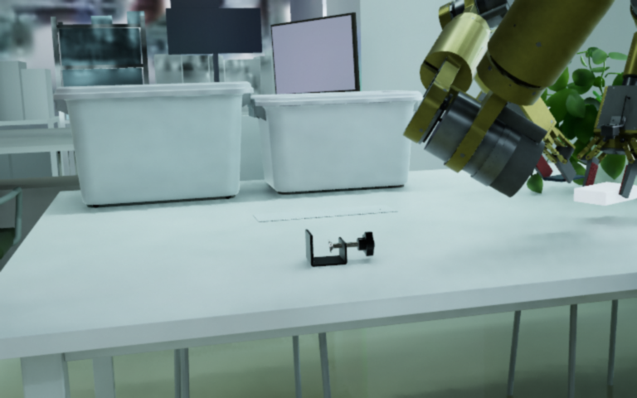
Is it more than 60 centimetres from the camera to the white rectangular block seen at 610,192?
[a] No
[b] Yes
b

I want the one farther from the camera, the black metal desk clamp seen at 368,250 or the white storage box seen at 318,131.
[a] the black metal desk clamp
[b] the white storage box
b

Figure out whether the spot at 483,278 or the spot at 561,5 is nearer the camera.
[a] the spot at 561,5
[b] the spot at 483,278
a

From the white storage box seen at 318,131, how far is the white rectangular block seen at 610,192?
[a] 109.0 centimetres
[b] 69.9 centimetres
b

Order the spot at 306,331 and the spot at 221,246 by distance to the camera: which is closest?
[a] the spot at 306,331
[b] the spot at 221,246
a

